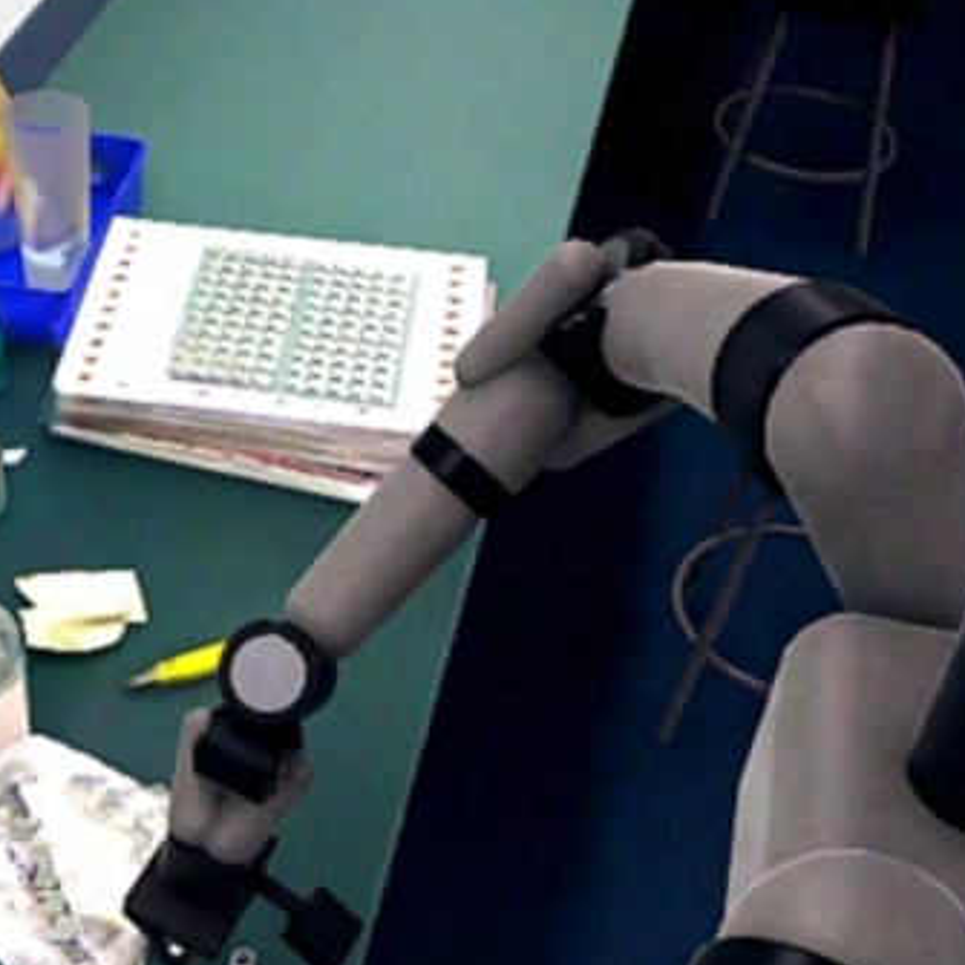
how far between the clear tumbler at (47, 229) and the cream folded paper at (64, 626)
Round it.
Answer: Approx. 49 cm.
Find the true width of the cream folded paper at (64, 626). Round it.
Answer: Approx. 10 cm.
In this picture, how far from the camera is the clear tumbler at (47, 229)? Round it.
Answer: Approx. 169 cm.
